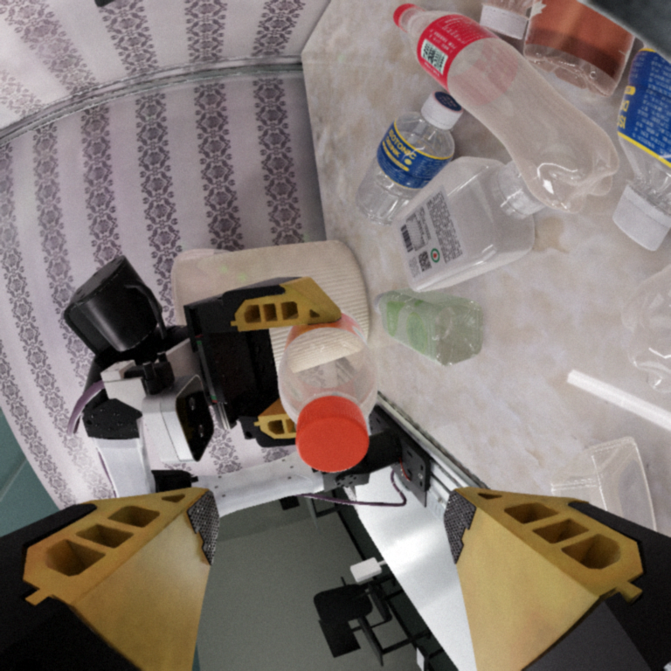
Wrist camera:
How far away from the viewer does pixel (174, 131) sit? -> about 54.3 cm
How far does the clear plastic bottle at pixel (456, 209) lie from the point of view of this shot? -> about 21.3 cm
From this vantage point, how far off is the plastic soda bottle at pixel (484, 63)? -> about 13.3 cm
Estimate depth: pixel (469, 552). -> about 6.8 cm
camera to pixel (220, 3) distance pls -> about 30.5 cm
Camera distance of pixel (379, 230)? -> about 43.9 cm
